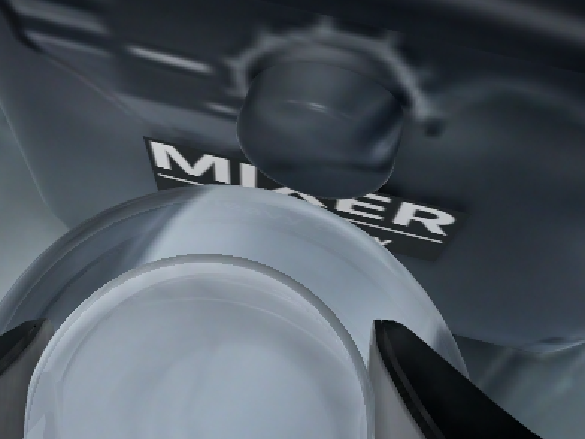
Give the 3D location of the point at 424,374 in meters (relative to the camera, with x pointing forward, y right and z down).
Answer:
(0.082, 0.014, 0.016)

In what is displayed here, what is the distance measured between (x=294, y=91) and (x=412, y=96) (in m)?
0.021

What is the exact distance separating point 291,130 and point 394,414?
68 mm

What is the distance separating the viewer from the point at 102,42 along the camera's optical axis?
14.3cm

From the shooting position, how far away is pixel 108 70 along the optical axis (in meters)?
0.153

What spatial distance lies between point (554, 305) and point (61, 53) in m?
0.146

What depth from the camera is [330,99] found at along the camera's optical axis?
13.0 cm

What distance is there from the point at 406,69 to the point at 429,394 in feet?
0.228

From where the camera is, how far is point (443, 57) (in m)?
0.129

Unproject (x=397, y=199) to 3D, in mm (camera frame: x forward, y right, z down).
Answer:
(171, 23, -4)

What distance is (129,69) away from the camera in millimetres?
150

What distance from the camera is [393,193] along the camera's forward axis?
0.175 metres

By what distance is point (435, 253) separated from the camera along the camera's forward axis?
196mm

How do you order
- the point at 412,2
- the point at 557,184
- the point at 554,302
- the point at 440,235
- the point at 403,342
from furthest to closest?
the point at 554,302, the point at 440,235, the point at 557,184, the point at 412,2, the point at 403,342

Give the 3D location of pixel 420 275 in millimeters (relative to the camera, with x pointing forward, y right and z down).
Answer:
(222, 36, 16)

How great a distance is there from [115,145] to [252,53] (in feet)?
0.208

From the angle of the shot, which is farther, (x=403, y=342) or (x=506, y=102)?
(x=506, y=102)

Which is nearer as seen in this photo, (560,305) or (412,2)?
(412,2)

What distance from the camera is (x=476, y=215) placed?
17.6 centimetres

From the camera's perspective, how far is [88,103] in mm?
168

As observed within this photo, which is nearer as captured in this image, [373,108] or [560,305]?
[373,108]

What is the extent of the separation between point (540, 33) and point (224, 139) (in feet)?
0.229

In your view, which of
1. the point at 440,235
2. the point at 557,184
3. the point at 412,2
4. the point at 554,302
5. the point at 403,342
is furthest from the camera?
the point at 554,302
